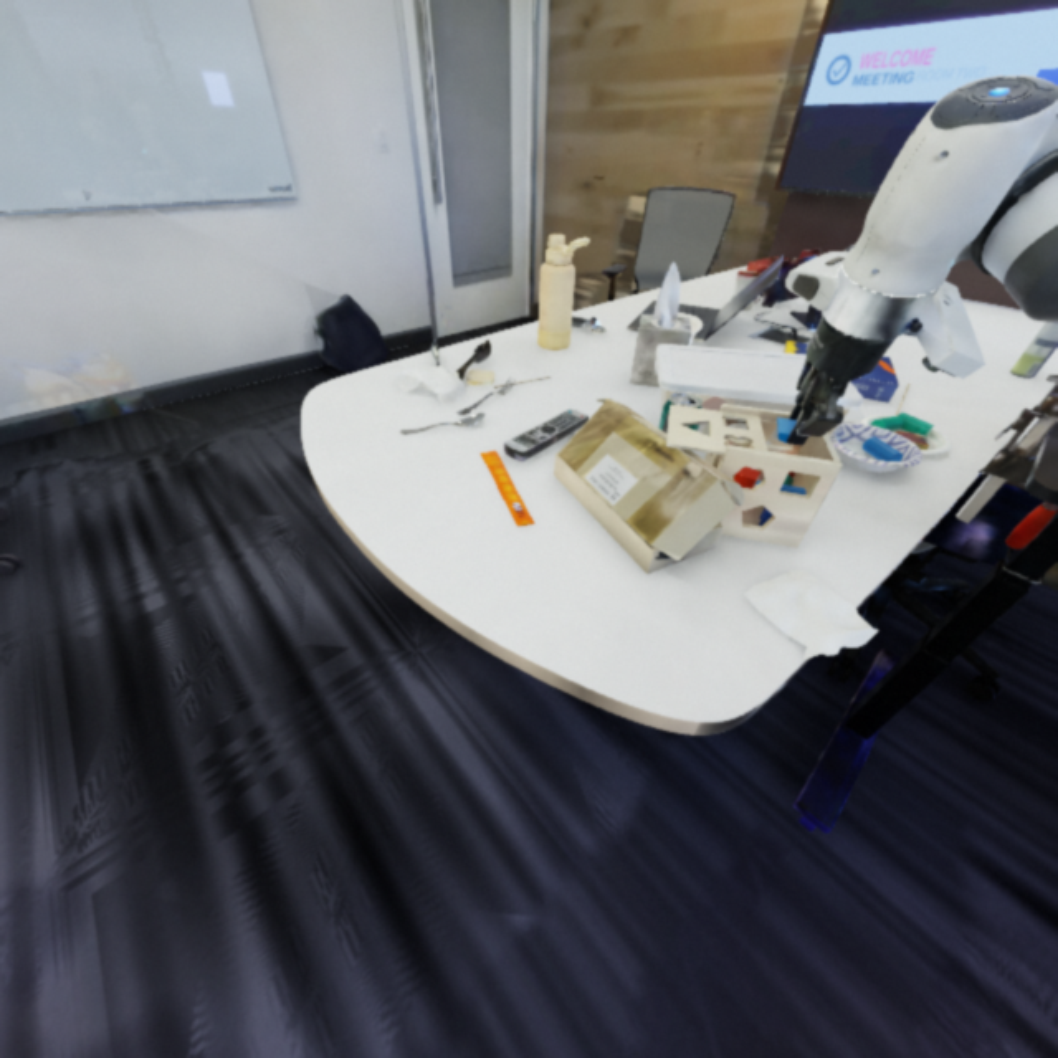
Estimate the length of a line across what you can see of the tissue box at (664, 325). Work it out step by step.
True span ≈ 11.5 cm
Opposite edges: (640, 321), (690, 330)
Span in the image = √((690 − 640)² + (330 − 321)²) = 51 px
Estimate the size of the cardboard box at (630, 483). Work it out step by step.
True span ≈ 27.8 cm
Opposite edges: (568, 439), (716, 545)
Span in the image = √((716 − 568)² + (545 − 439)²) = 182 px
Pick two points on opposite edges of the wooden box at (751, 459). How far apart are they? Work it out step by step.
True span ≈ 19.5 cm
Opposite edges: (738, 537), (761, 408)
Span in the image = √((761 − 738)² + (537 − 408)²) = 131 px
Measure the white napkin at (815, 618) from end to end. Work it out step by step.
True span ≈ 11.1 cm
Opposite edges: (777, 577), (842, 646)
Span in the image = √((842 − 777)² + (646 − 577)²) = 95 px
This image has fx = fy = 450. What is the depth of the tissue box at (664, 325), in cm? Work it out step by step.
Depth = focal length × true span ÷ span in the image = 450 × 11.5 ÷ 51 = 101.5 cm
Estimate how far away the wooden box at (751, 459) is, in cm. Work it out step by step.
Depth = focal length × true span ÷ span in the image = 450 × 19.5 ÷ 131 = 67.0 cm
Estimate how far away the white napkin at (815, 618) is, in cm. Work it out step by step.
Depth = focal length × true span ÷ span in the image = 450 × 11.1 ÷ 95 = 52.6 cm
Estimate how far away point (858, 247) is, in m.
0.429
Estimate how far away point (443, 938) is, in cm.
88.8
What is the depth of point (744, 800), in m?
1.085
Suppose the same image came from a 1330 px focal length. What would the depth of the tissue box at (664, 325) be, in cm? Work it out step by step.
Depth = focal length × true span ÷ span in the image = 1330 × 11.5 ÷ 51 = 299.9 cm
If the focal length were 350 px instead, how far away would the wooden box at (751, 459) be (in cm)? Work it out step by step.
Depth = focal length × true span ÷ span in the image = 350 × 19.5 ÷ 131 = 52.1 cm
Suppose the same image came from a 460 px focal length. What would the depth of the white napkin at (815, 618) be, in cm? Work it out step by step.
Depth = focal length × true span ÷ span in the image = 460 × 11.1 ÷ 95 = 53.7 cm
